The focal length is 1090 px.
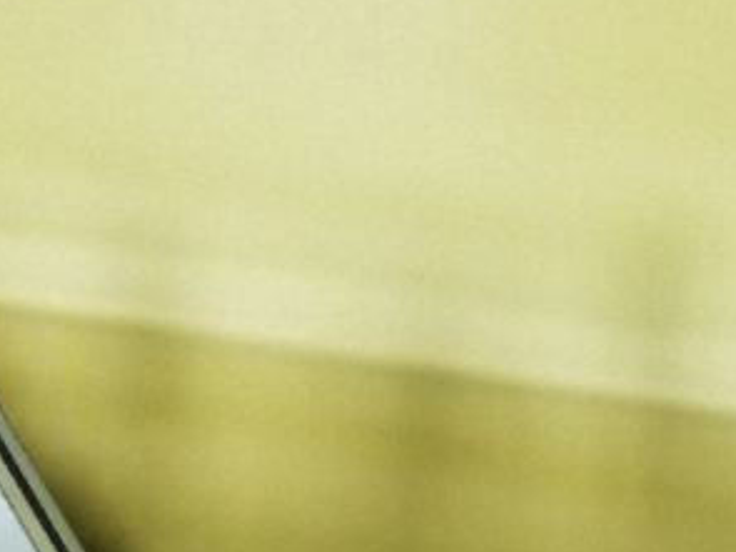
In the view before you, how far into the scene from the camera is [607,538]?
150mm

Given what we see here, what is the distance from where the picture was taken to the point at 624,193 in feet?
0.469

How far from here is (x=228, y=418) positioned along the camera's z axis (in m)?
0.148

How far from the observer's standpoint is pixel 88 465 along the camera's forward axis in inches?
5.88

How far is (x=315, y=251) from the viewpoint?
14.5 cm

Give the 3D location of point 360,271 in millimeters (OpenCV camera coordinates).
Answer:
(-1, -1, 145)

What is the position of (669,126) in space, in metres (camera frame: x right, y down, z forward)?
(0.040, -0.020, 0.142)

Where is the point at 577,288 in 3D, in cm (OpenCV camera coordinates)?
(2.8, 0.1, 14.5)

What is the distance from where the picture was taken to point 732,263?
0.144 m

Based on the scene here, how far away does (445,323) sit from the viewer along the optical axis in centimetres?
14.6

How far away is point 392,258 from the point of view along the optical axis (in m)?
0.145

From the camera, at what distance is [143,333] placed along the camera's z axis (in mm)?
147
